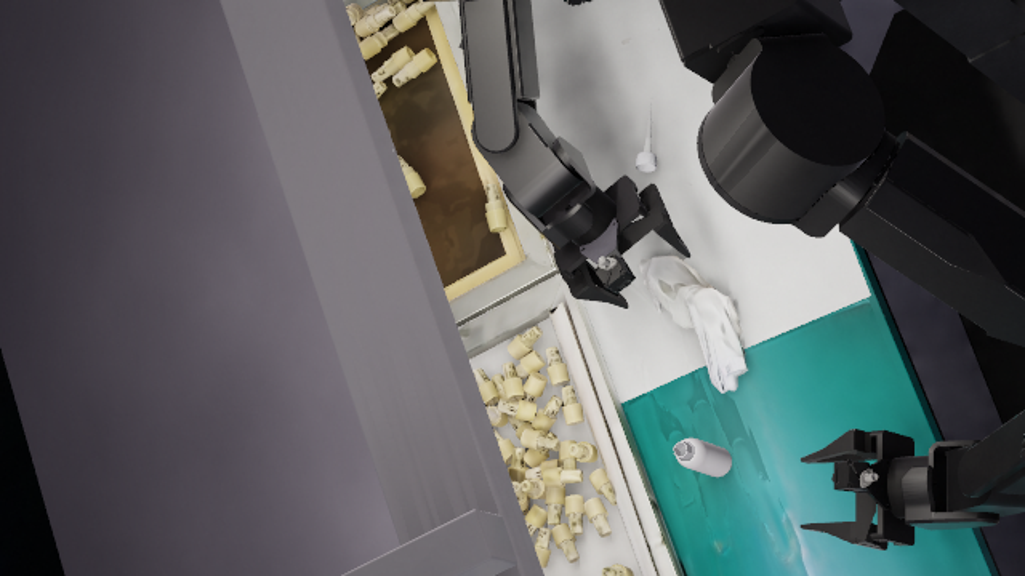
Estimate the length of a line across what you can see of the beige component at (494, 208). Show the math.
Physical size: about 5.2 cm
Edge pixels: (489, 184), (499, 231)
Apparent size = sqrt((499 - 489)^2 + (231 - 184)^2) = 48 px
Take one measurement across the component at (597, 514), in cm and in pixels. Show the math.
Physical size: about 4.2 cm
Edge pixels: (589, 499), (608, 535)
Apparent size = sqrt((608 - 589)^2 + (535 - 499)^2) = 41 px
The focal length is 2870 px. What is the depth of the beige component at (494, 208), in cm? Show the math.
Depth = focal length * physical size / apparent size = 2870 * 5.2 / 48 = 310.9 cm
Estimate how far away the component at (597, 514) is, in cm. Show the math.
Depth = focal length * physical size / apparent size = 2870 * 4.2 / 41 = 294.0 cm
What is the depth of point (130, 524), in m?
2.82
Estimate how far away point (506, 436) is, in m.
3.02
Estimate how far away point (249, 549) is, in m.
2.74
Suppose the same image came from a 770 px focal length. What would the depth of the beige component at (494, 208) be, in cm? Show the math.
Depth = focal length * physical size / apparent size = 770 * 5.2 / 48 = 83.4 cm
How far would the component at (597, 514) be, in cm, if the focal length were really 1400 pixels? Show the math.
Depth = focal length * physical size / apparent size = 1400 * 4.2 / 41 = 143.4 cm
